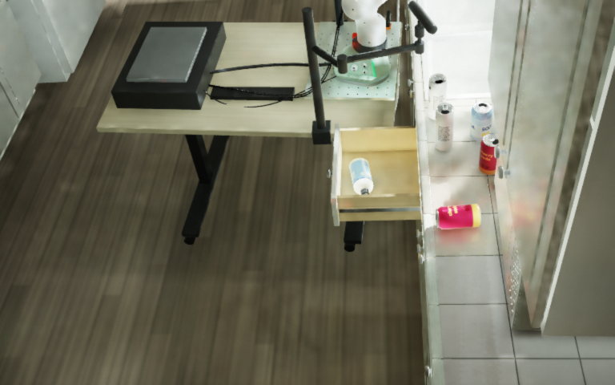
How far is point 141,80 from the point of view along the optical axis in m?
2.838

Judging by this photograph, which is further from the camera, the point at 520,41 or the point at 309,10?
the point at 309,10

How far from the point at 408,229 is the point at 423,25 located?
4.105ft

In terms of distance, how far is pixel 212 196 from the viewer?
352.9cm

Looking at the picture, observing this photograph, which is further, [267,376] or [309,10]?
[267,376]

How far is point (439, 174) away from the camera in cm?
220.7

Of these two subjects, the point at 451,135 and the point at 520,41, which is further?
the point at 451,135

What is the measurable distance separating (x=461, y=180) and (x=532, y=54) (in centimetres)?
93.2

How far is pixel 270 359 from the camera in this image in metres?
2.868

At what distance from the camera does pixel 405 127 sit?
2.478 meters

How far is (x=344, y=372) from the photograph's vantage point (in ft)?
9.164

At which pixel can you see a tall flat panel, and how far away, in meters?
[559, 104], 1.078 meters

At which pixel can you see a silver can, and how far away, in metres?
[440, 121], 2.183 metres

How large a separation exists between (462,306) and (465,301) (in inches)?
0.70

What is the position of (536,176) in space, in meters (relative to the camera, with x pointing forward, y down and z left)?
(1.269, -0.028, -0.407)

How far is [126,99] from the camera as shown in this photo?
284.3 centimetres

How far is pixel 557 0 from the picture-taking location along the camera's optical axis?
3.511 feet

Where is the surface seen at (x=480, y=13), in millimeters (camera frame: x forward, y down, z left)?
(3084, -775, -751)

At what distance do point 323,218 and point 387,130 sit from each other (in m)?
0.948
